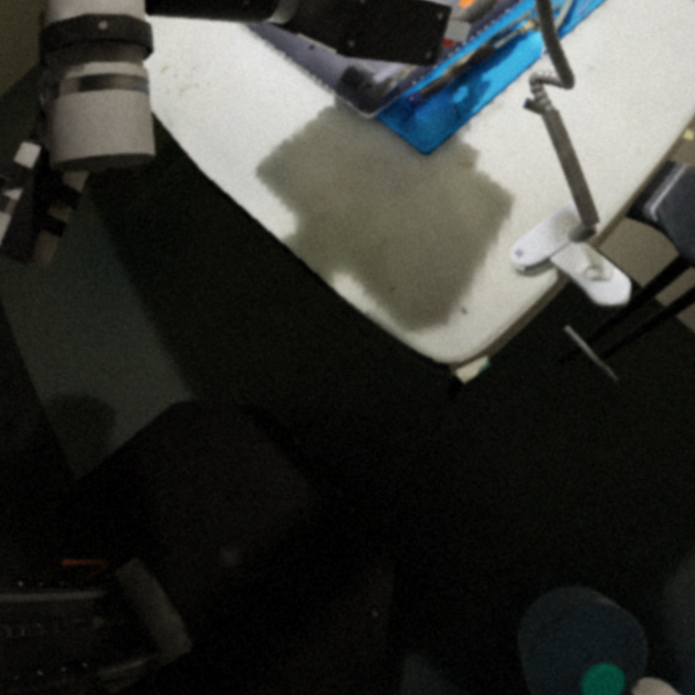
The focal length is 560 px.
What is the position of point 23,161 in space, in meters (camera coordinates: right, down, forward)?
(-0.326, -0.173, 0.475)

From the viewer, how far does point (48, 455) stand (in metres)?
1.28

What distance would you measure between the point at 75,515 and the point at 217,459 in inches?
11.38

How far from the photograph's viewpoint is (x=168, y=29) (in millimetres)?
593

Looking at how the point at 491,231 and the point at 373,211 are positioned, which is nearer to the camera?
the point at 491,231

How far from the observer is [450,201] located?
1.409 feet

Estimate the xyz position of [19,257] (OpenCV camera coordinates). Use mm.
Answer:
(-312, -73, 470)

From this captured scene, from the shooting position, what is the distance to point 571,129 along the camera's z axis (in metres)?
0.42

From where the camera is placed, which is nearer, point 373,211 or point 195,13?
point 195,13

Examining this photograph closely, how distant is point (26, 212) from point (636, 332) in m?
0.80

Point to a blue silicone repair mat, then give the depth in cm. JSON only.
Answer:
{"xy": [493, 72], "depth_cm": 45.3}

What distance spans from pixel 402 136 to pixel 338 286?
0.14 meters

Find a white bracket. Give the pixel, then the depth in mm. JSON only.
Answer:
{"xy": [528, 252], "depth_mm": 391}

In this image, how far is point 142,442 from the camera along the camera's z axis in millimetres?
884

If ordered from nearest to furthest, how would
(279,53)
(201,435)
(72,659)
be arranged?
(279,53), (72,659), (201,435)

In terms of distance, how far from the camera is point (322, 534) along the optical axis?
2.549 ft

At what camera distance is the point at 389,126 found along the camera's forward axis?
0.46 metres

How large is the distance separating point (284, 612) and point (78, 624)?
11.03 inches

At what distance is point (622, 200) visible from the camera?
0.39 meters
